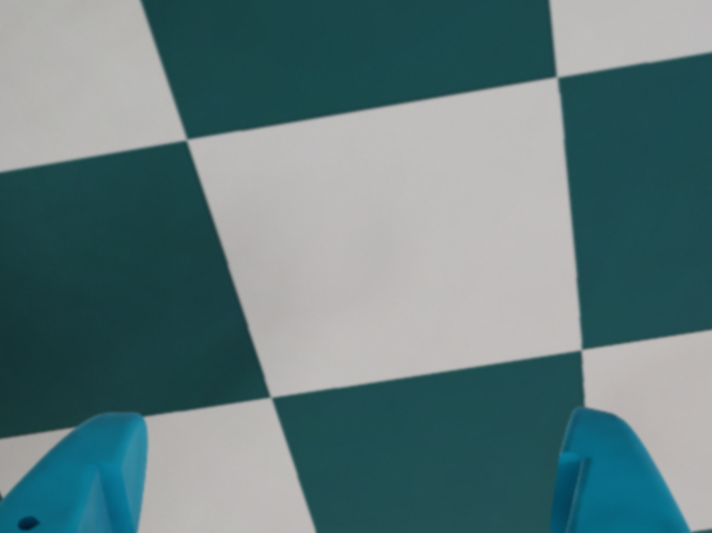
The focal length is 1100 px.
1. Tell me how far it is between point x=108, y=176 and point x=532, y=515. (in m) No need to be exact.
0.11 metres or so.
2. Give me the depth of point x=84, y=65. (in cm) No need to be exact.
The depth is 16 centimetres.
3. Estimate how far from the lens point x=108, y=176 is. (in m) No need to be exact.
Around 0.17 metres.
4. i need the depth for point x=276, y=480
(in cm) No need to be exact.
It's about 22 centimetres away.
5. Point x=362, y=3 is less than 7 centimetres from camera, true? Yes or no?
no
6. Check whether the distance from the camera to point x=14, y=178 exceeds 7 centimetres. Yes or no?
yes
